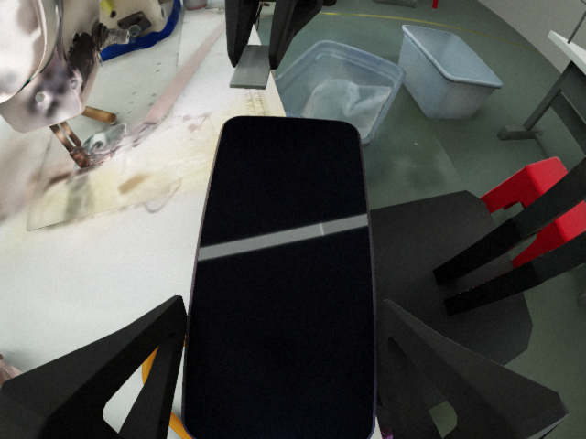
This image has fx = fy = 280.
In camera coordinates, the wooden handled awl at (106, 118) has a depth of 0.255 m.
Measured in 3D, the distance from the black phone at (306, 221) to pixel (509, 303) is 0.945 m.
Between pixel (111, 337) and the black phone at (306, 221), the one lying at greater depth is the black phone at (306, 221).
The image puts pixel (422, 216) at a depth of 0.826 m.
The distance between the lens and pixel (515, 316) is 0.681 m.
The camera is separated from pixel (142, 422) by 0.069 m.
